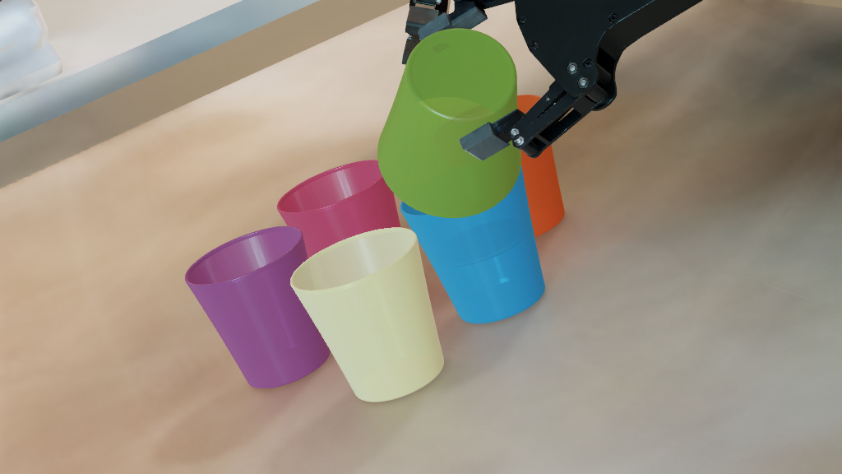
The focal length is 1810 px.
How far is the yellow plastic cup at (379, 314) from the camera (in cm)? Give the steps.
True span ~ 6.6 cm
Endpoints: (325, 342), (427, 291)
Apparent span = sqrt((427 - 325)**2 + (342 - 291)**2) = 114 px
Depth = focal length * true span / apparent span = 1810 * 6.6 / 114 = 104.8 cm
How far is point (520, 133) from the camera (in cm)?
88.3
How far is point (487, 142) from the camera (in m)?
0.895
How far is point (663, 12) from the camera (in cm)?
87.4
